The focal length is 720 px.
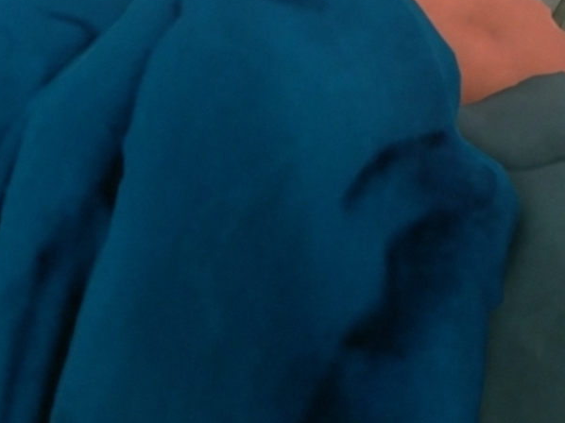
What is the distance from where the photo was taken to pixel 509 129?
0.132m

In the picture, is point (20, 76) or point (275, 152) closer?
point (275, 152)

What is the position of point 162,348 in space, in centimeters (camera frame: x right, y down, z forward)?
(-1.5, 1.7, 9.1)

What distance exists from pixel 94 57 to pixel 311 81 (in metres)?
0.035

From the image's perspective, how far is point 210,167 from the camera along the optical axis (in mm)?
96

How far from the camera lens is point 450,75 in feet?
0.369

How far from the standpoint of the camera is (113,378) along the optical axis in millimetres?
91

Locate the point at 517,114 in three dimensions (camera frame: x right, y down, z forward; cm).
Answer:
(4.5, -1.9, 13.6)

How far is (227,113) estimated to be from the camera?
0.097m

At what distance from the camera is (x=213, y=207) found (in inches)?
3.73

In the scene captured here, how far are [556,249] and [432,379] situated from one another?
2.8cm

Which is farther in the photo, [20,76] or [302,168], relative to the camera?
[20,76]

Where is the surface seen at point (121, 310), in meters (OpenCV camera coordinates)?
(-0.020, 0.013, 0.094)

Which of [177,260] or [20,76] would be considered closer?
[177,260]

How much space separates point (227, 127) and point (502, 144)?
0.057 m

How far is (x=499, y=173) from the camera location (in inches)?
4.08

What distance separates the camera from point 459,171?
0.316 feet

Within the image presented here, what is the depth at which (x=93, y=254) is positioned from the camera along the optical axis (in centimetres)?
10.8

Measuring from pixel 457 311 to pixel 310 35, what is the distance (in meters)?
0.045
